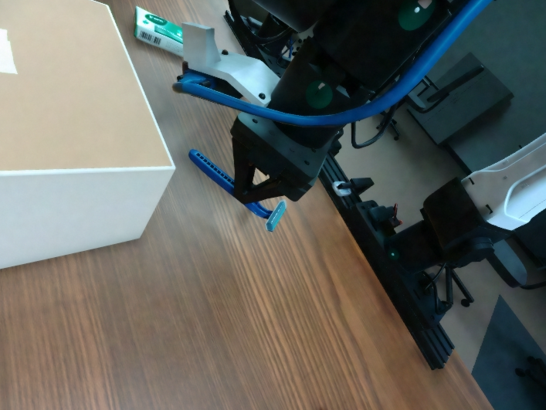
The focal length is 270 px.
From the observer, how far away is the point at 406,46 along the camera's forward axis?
5.68 inches

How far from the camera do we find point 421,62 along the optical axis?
0.333ft

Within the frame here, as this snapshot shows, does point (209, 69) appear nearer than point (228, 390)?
Yes

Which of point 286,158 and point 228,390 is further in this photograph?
point 228,390

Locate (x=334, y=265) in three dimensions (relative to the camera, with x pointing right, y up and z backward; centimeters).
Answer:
(8.6, -8.5, -37.8)

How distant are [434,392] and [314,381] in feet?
0.66

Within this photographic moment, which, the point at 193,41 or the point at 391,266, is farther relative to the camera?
the point at 391,266

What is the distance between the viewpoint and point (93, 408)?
17.5cm

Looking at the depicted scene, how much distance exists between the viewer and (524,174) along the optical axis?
26.6cm

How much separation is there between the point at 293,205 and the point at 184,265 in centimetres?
19.0

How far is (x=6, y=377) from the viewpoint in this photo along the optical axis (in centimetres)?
16.1

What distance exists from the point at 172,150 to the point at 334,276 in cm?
26.3

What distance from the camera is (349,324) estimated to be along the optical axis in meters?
0.34

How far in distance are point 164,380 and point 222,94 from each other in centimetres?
20.5

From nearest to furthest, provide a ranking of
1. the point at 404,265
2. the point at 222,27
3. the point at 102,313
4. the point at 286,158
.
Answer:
the point at 286,158
the point at 102,313
the point at 404,265
the point at 222,27

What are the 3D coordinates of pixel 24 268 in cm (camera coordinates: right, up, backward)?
(-17.5, -4.4, -19.1)

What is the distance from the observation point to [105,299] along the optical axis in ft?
0.68

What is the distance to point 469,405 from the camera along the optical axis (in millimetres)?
381

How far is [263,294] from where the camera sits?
290 mm

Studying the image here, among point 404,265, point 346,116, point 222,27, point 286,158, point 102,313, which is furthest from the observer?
point 222,27

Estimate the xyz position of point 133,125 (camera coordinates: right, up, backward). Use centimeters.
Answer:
(-9.3, 5.3, -17.9)

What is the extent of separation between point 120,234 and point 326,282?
0.25m

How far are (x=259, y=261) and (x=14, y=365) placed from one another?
0.668 feet
